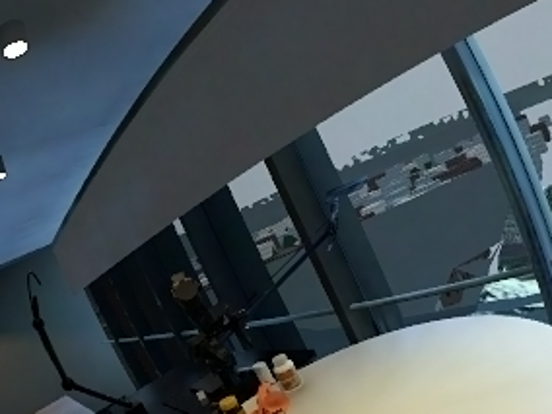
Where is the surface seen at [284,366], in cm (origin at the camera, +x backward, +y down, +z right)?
(-98.7, 40.3, 1.7)

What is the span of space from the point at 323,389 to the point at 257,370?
0.550 ft

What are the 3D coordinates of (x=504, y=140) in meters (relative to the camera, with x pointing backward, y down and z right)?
(-1.243, -0.236, 0.776)

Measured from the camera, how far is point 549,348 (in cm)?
60.7

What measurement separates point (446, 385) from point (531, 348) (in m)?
0.18

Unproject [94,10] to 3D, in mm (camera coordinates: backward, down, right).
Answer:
(-1526, -843, -799)

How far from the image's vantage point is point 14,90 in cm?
173.5

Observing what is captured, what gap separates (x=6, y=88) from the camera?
167.7 cm

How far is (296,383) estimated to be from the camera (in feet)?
3.23

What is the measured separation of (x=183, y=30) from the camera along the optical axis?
2.07m

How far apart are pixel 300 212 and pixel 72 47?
1.37 metres

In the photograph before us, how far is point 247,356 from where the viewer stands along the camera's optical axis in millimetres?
1628

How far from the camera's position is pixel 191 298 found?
995 millimetres

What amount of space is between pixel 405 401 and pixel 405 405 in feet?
0.05

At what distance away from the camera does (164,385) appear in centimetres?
171.7

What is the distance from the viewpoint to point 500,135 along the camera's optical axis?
1.23 m
